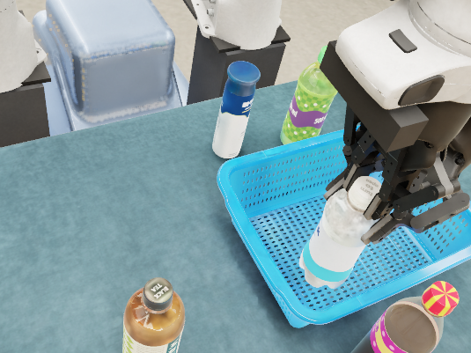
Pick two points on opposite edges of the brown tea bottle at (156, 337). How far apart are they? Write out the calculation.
Real size ~ 6.1 cm
Endpoints: (123, 334), (180, 340)
Size in the image = sqrt((180 - 123)**2 + (340 - 334)**2) = 57 px
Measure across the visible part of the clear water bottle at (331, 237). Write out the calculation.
Real size ~ 5.3 cm
Endpoints: (315, 229), (359, 253)
Size in the image = sqrt((359 - 315)**2 + (253 - 229)**2) = 50 px
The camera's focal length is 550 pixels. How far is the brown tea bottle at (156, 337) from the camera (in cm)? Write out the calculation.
Depth = focal length * real size / size in the image = 550 * 6.1 / 57 = 58.9 cm
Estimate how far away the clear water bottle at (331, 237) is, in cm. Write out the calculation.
Depth = focal length * real size / size in the image = 550 * 5.3 / 50 = 58.3 cm
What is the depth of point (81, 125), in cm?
111.7
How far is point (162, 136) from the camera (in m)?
0.932
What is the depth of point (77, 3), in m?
1.066
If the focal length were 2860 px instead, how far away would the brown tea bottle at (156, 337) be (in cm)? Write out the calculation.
Depth = focal length * real size / size in the image = 2860 * 6.1 / 57 = 306.1 cm
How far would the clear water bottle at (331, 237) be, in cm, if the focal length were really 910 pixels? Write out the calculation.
Depth = focal length * real size / size in the image = 910 * 5.3 / 50 = 96.5 cm
